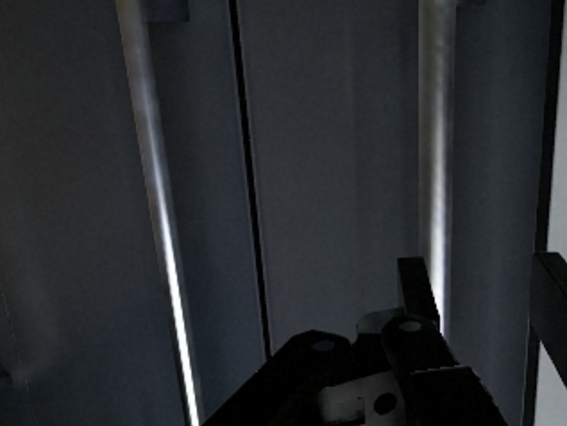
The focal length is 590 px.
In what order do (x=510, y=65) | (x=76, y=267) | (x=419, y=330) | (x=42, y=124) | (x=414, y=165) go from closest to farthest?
(x=419, y=330)
(x=510, y=65)
(x=414, y=165)
(x=42, y=124)
(x=76, y=267)

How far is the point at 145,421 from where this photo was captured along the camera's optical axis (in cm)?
46.7

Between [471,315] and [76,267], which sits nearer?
[471,315]

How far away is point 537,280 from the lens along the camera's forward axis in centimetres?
15.2

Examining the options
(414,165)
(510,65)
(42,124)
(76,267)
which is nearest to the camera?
(510,65)

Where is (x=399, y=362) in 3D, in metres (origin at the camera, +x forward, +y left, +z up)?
(0.108, -0.022, -0.028)

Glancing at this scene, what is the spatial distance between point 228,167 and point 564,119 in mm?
187

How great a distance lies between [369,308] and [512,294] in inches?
3.02

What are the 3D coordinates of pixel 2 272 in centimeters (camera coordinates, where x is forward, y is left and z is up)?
(53.8, 24.0, -5.3)

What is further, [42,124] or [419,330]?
[42,124]

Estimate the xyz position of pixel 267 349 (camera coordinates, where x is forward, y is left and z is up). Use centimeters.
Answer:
(35.6, 0.9, -8.3)

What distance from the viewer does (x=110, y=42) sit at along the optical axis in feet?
1.193

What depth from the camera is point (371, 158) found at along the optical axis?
272mm

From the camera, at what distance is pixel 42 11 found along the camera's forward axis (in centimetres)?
39.5

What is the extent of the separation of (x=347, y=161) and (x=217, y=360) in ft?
0.585

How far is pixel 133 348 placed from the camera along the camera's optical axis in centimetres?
44.7

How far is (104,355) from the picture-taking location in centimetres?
47.5

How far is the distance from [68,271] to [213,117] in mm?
212

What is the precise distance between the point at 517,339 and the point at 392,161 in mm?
97

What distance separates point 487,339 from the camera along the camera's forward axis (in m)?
0.260

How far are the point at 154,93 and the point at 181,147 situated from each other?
0.050 m

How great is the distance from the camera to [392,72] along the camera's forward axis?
0.253 metres

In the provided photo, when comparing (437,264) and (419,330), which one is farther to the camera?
(437,264)
